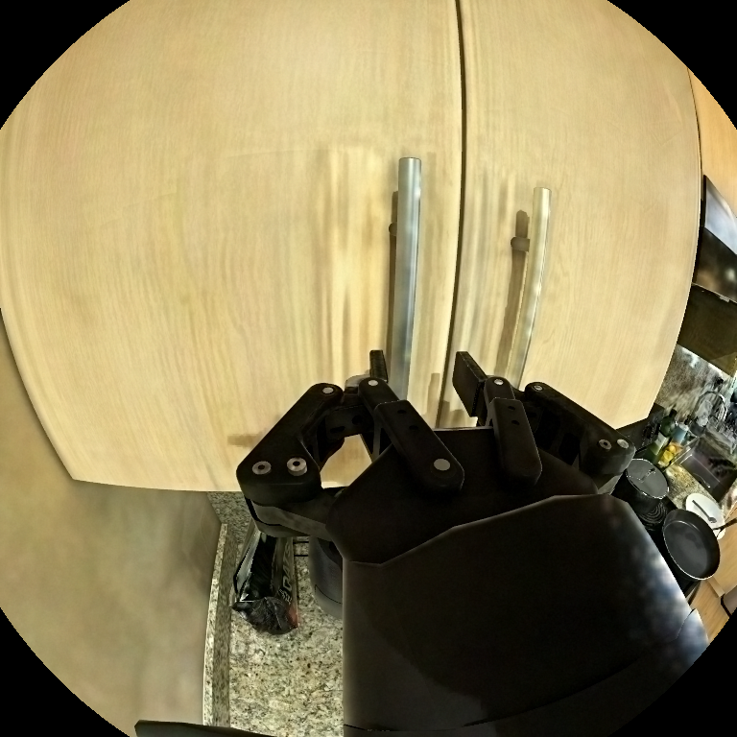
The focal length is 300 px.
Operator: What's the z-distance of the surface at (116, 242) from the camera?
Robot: 14.0 centimeters
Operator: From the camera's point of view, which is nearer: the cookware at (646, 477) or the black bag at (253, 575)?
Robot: the black bag
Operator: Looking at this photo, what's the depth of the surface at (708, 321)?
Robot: 56.2 centimeters
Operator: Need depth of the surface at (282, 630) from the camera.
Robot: 49.6 centimeters
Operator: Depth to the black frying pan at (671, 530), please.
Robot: 56.2 centimeters
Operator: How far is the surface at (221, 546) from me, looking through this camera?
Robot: 62.3 centimeters
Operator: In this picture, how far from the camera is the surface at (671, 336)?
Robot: 27.3 centimeters
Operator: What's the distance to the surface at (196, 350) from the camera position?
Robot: 18.5 centimeters
